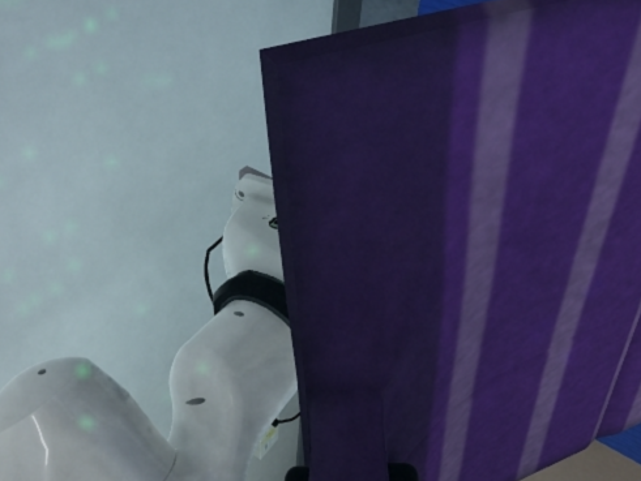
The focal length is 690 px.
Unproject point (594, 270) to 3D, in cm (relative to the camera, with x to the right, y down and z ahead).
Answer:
(5.3, 0.6, 13.1)

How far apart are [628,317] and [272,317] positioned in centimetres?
52.8

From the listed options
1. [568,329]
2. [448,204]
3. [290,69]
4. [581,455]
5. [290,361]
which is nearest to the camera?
[290,69]

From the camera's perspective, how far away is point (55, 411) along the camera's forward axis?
52.2 centimetres

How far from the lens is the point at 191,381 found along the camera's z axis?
627 millimetres

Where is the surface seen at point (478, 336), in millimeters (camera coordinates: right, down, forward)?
(28, 17, 122)

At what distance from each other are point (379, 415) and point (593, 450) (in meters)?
0.53

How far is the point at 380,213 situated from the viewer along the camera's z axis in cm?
9.3

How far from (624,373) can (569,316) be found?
0.140ft

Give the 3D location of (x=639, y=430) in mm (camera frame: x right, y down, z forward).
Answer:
(179, 107, 385)

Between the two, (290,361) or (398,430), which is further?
(290,361)

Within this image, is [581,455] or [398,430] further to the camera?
[581,455]

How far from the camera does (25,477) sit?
1.682 ft

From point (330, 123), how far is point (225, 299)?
636 millimetres

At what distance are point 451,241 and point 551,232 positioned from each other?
0.97 inches

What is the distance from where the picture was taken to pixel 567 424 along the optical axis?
0.17 metres

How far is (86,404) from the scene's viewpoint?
53.5 centimetres

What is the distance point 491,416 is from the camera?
0.14 m

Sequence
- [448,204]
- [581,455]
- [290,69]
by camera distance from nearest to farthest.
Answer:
[290,69] → [448,204] → [581,455]

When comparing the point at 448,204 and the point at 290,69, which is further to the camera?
the point at 448,204

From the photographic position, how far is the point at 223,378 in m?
0.61

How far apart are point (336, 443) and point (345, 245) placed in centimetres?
2.8

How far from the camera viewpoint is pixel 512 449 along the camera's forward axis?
16.1 cm
